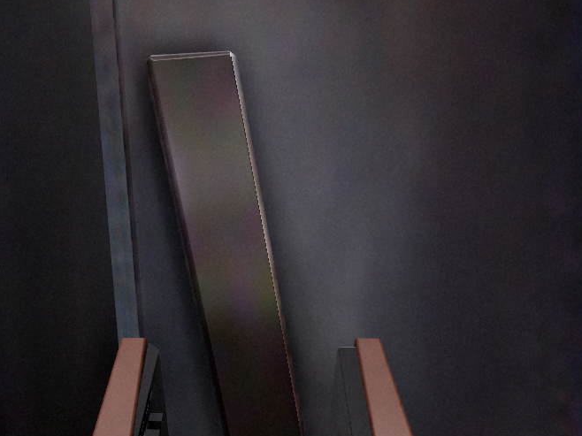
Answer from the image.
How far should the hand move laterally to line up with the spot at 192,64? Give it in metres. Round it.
Left: 0.01 m
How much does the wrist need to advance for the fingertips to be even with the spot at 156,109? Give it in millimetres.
About 39 mm
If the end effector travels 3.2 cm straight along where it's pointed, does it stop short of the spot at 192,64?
Yes
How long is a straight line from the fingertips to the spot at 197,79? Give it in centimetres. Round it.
About 6 cm
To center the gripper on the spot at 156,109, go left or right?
Left
